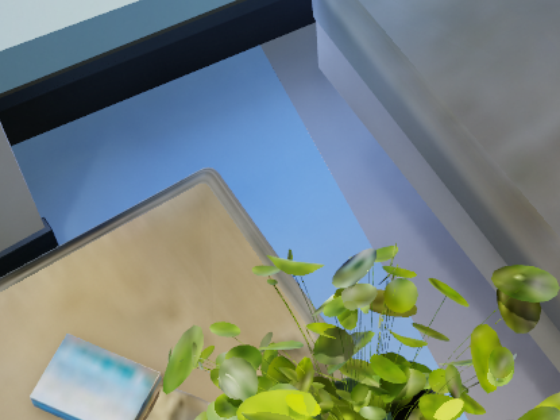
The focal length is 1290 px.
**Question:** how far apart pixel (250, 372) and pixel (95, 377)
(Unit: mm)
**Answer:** Around 286 mm, point to point.

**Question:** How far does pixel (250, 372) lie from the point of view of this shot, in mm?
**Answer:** Roughly 1032 mm from the viewpoint.

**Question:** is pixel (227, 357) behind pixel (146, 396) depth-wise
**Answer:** no

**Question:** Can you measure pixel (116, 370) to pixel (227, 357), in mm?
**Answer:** Roughly 258 mm.

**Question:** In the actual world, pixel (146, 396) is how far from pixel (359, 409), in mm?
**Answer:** roughly 272 mm

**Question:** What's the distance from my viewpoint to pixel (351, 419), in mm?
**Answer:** The depth is 1132 mm.

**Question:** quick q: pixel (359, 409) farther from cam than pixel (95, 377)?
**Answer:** no

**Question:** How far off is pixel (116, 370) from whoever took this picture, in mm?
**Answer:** Roughly 1272 mm from the viewpoint.

